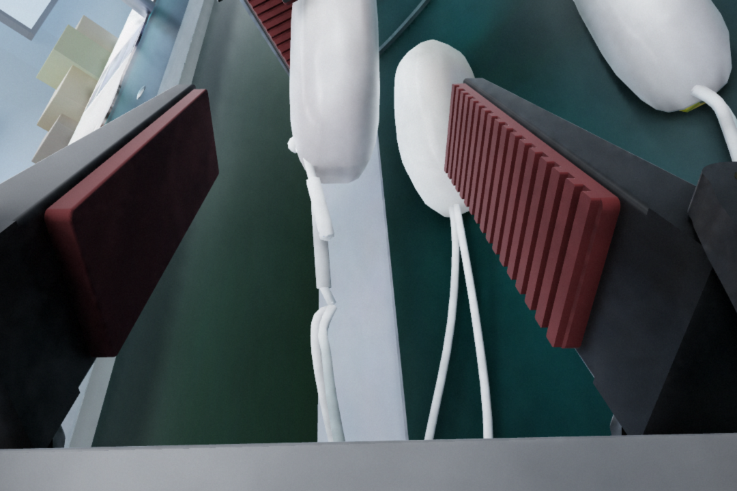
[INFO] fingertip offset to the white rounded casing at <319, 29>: left: 0.3 cm, up: 1.9 cm, forward: 4.2 cm
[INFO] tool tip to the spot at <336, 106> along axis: 3.0 cm
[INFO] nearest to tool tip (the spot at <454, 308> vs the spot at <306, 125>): the spot at <306, 125>
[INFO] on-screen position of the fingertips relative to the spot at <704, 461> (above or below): above
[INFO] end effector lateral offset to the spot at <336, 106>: right: 0.2 cm
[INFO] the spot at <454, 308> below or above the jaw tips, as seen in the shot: below
